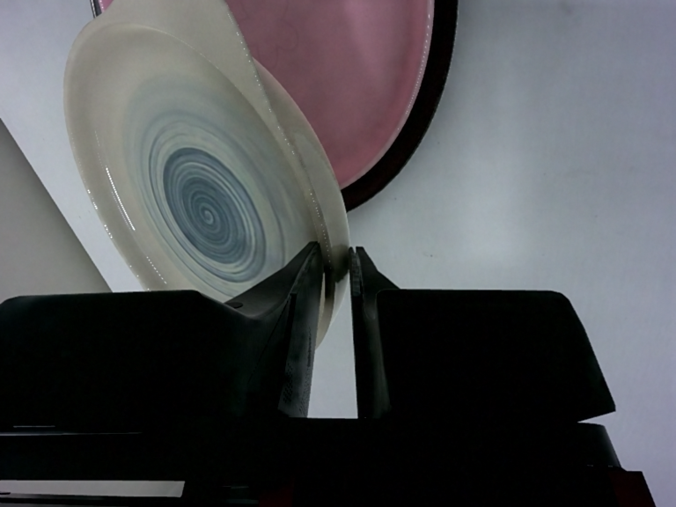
I wonder if the surface at (x=226, y=216) is further away from the camera than the surface at (x=297, y=331). (Y/N)
Y

I wonder if the surface at (x=602, y=444) is further away from the camera than the surface at (x=107, y=283). (Y/N)
N

Camera distance of the surface at (x=569, y=209)?
0.203 meters

Checking: how far is the surface at (x=173, y=192) from my camera right now?
0.198 meters

Depth reading at the surface at (x=488, y=217)?
0.223 meters

What's the as-the-crow-flies distance from the surface at (x=226, y=216) to the surface at (x=297, y=331)?
0.111 meters

